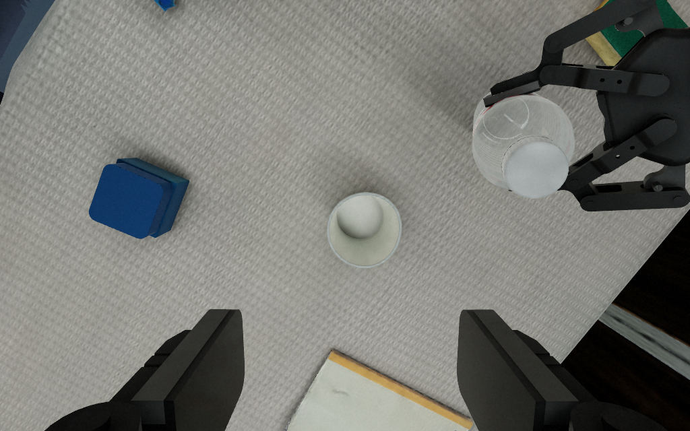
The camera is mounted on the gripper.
Query: How far from the camera would you say the white paper cup @ (374,231) is (cm)?
Result: 43.8
Query: The surface at (647,137) and the surface at (120,132): how much farther off is the second one (cm)?
Result: 18.2
Query: what is distance of the blue block @ (151,207) to the camera
I need it in cm.
Result: 37.5
Query: Is the surface at (25,56) or is the surface at (257,427) the farther one from the camera?
Result: surface at (257,427)
